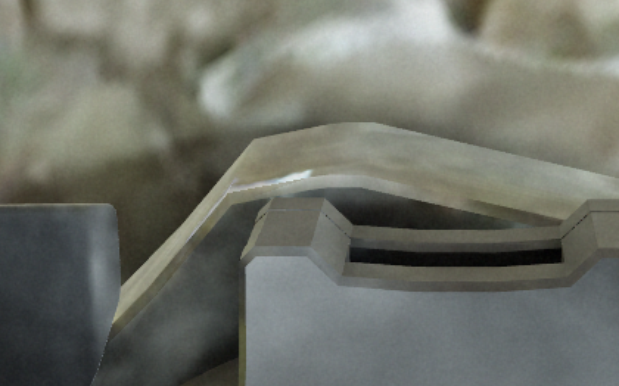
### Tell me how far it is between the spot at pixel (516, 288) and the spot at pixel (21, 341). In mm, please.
47

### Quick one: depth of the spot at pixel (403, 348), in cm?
16.7

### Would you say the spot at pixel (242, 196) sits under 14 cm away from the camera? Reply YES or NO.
NO

